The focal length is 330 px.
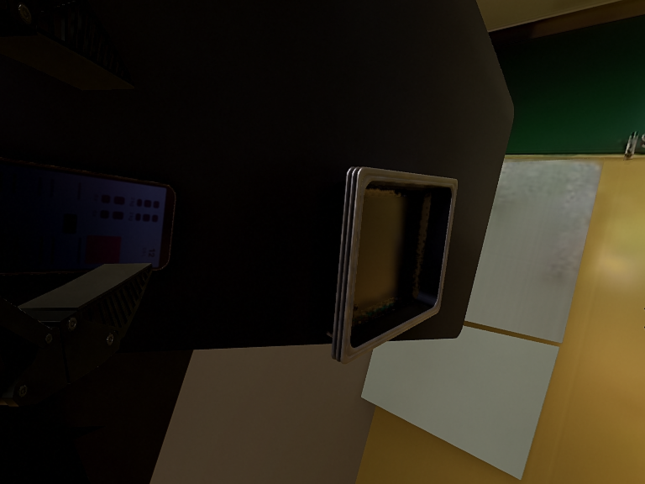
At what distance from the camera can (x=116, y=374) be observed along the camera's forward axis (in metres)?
0.623

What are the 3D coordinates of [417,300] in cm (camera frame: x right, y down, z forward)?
(18.5, 11.6, 68.6)

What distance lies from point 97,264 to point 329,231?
28.7 cm

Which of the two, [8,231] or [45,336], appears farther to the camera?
[8,231]

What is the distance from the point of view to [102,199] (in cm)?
24.1

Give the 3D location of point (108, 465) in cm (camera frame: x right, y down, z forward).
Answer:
(-44.1, 46.3, 64.0)

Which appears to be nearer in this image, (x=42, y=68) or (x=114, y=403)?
(x=42, y=68)

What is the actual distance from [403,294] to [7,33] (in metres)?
0.651

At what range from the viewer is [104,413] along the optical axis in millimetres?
617

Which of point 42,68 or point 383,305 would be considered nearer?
point 42,68

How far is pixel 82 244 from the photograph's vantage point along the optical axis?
23.5 centimetres

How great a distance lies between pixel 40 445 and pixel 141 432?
2.873ft

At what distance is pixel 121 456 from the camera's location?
25.91 inches

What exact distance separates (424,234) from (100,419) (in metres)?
0.736

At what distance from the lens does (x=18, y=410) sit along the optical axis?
0.505 metres

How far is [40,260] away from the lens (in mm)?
216

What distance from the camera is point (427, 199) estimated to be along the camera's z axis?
0.665 meters
